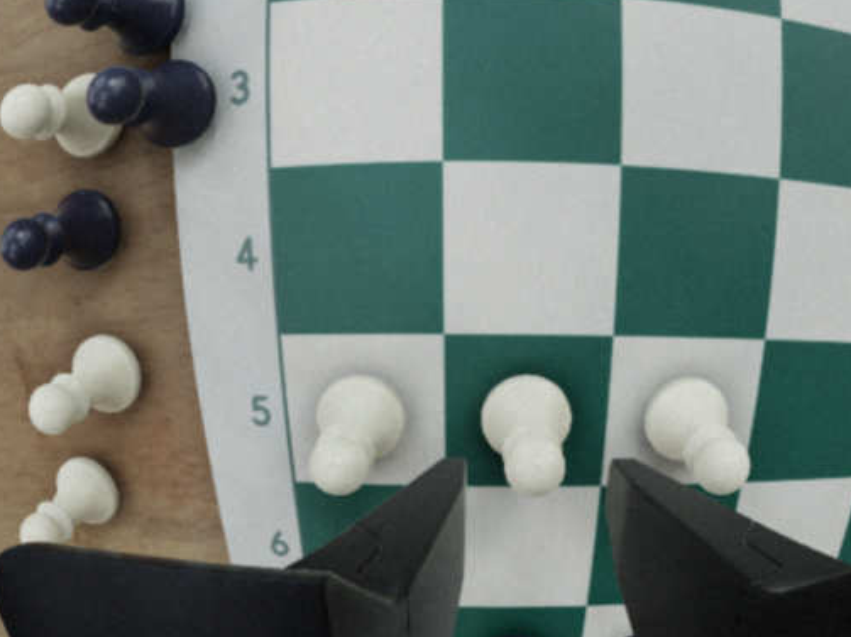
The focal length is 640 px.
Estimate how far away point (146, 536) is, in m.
0.167
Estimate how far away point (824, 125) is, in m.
0.124
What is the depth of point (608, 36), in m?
0.120
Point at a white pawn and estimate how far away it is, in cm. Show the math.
Position in the image: (533, 413)
Endpoints: (483, 435), (566, 435)
Size in the image = 566 - 483 = 83 px
Actual size ≈ 1.9 cm
Distance = focal length · actual size / size in the image = 640 · 1.9 / 83 = 14.7 cm
